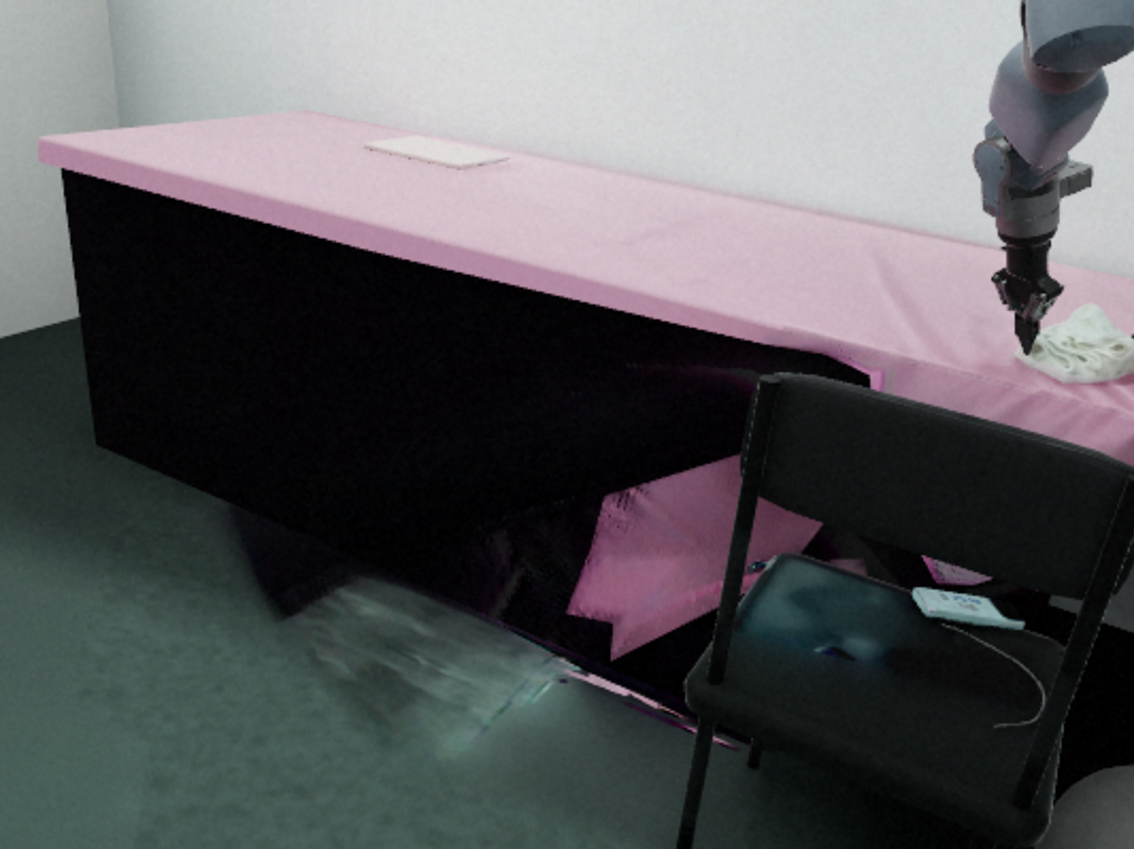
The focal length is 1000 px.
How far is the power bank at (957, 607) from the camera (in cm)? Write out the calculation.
Actual size: about 14.8 cm
Endpoints: (915, 601), (1023, 618)
Size in the image = sqrt((1023 - 915)^2 + (618 - 601)^2) = 109 px
Distance from the camera = focal length * actual size / size in the image = 1000 * 14.8 / 109 = 135.8 cm
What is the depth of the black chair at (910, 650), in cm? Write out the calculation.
Actual size: about 38.1 cm
Endpoints: (719, 606), (1076, 689)
Size in the image = sqrt((1076 - 719)^2 + (689 - 606)^2) = 367 px
Distance from the camera = focal length * actual size / size in the image = 1000 * 38.1 / 367 = 103.8 cm
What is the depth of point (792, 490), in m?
1.09
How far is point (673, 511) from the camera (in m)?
1.64
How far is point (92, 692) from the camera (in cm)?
167.8
